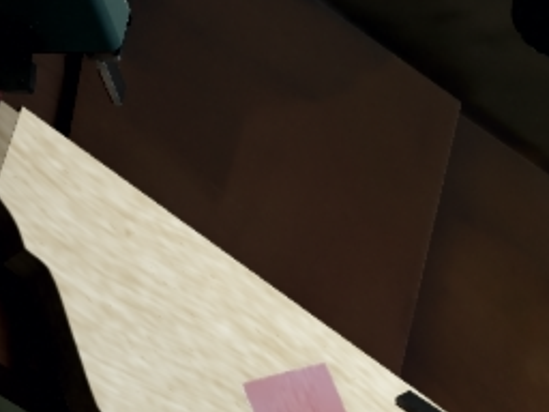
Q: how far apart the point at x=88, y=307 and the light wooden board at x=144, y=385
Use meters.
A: 0.07
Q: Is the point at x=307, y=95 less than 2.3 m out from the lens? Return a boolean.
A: false
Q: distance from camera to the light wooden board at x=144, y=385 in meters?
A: 3.12
